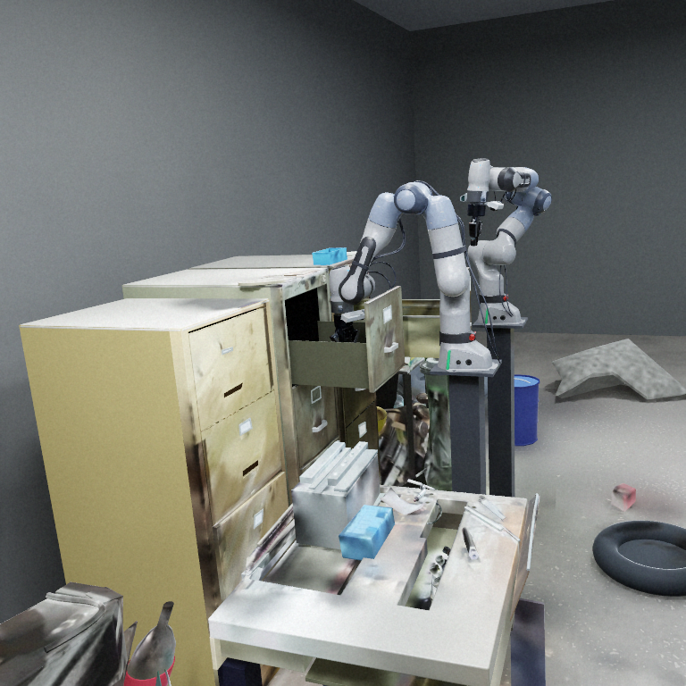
(1) Which is at a greater distance from the camera, the cream drawer seen at (221, 358) or the blue case seen at (372, 521)?
A: the blue case B: the cream drawer
Solution: B: the cream drawer
(2) I'd like to know the distance between the blue case seen at (372, 521) and point (444, 296).
A: 1.65 m B: 1.04 m
Solution: B: 1.04 m
(3) Distance from camera to the blue box seen at (318, 258) minus distance to point (243, 356): what is it?
A: 0.58 m B: 0.94 m
Solution: A: 0.58 m
(4) Is point (489, 390) nearer than 1.5 m to the camera or not?
A: Yes B: No
Solution: B: No
